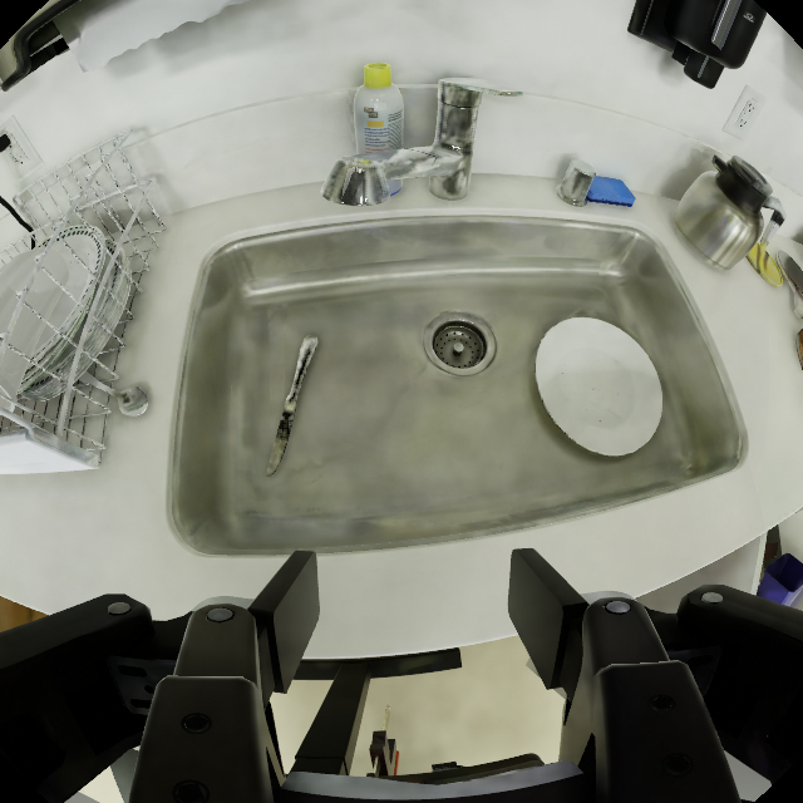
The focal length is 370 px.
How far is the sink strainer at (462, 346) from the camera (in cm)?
59.7
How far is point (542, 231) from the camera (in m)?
0.511
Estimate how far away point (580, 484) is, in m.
0.465
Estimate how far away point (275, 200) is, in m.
0.479
